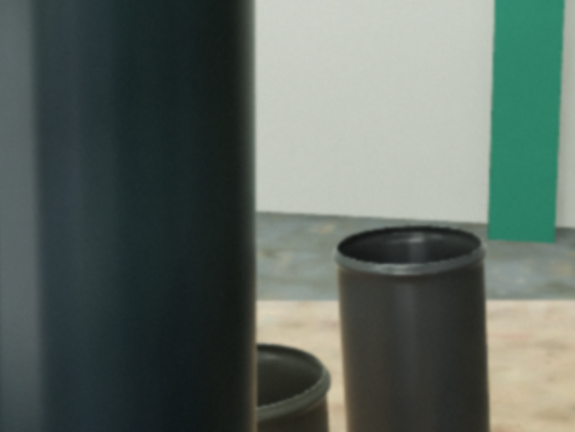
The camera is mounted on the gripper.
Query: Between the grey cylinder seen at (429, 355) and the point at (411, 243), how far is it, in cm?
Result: Looks like 9.2 cm.
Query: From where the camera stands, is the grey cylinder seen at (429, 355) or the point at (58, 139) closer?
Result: The point at (58, 139) is nearer.
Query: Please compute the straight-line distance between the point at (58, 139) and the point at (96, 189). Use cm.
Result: Estimated: 1.2 cm.
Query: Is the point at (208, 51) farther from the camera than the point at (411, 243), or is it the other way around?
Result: Farther: the point at (411, 243)
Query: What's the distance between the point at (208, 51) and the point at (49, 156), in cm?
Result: Around 3.8 cm.
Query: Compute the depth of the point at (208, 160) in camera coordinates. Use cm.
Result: Its depth is about 27.0 cm.
